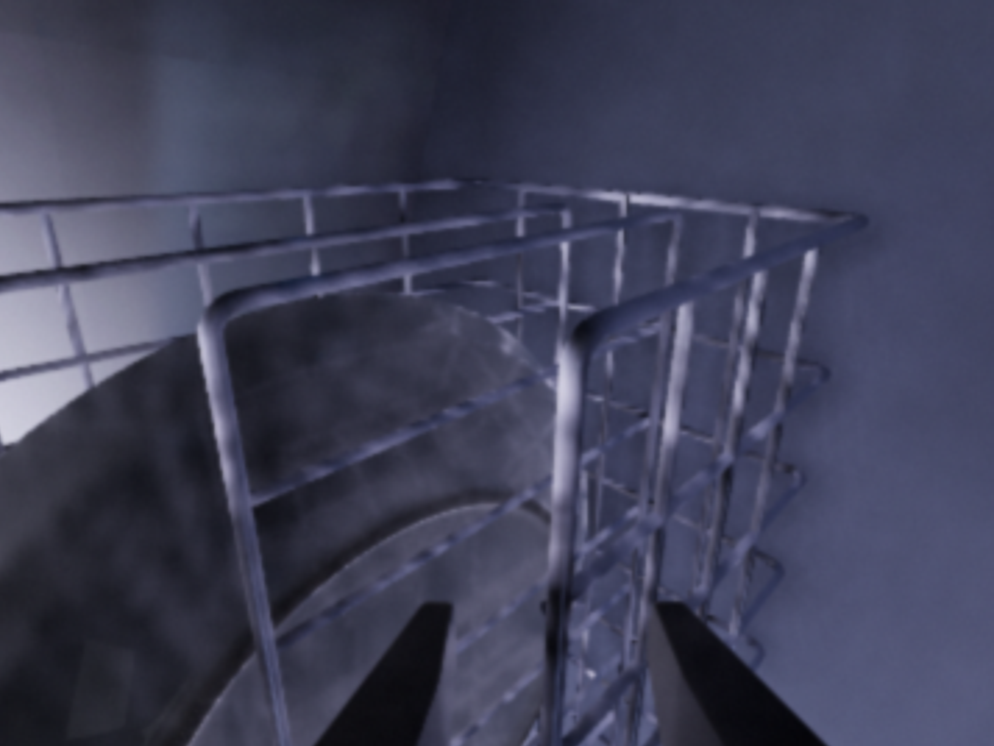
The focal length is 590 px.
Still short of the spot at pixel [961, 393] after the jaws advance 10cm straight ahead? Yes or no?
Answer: no
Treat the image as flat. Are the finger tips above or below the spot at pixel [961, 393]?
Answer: below
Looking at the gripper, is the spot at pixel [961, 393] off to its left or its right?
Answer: right
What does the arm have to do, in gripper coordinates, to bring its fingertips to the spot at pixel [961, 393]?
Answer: 8.6cm to the right, 1.5cm up, 4.7cm forward
